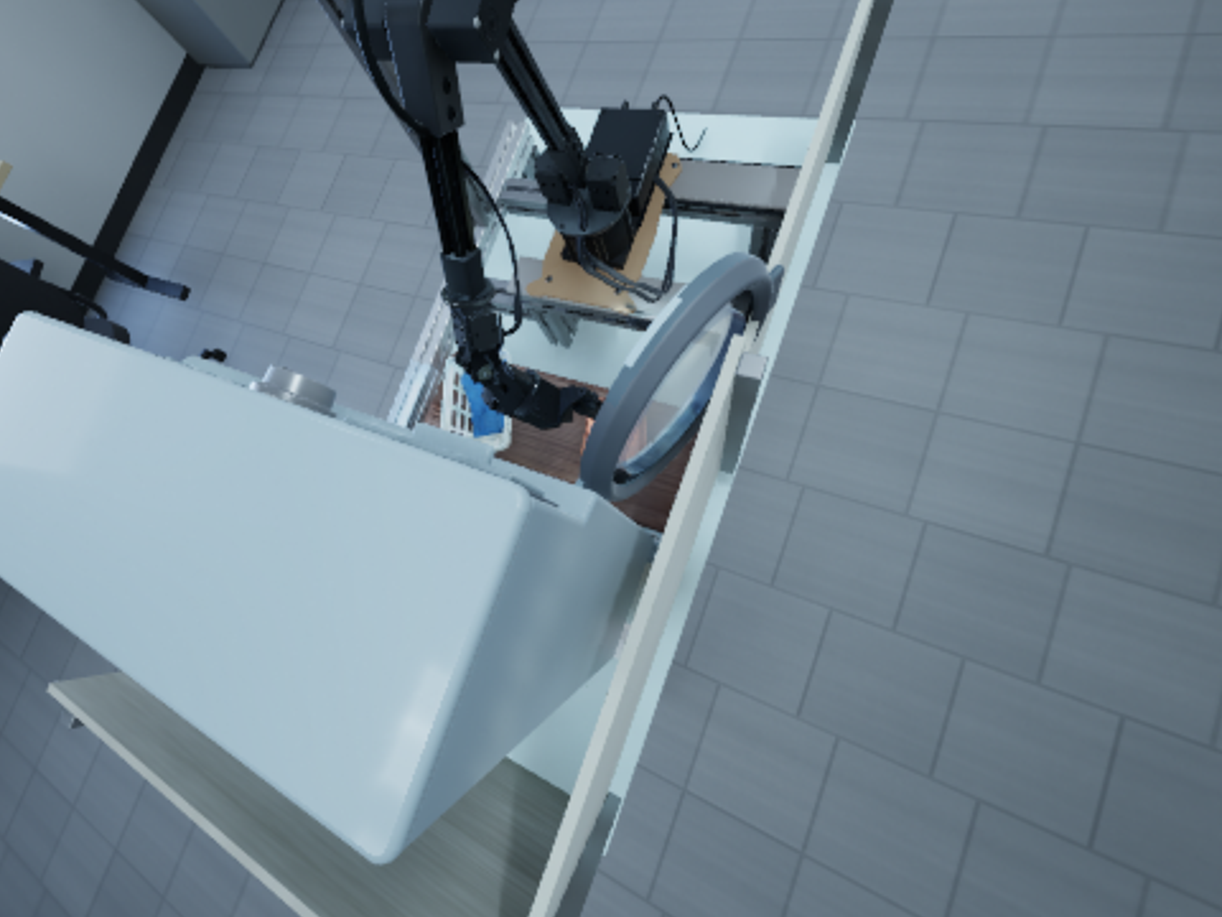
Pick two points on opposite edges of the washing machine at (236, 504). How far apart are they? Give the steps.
Physical span ≈ 40.2 cm
Opposite edges: (4, 343), (544, 719)
Apparent span = √((544 − 4)² + (719 − 343)²) = 658 px
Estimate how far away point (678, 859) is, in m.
1.28
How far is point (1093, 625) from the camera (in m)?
1.13
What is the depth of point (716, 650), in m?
1.36
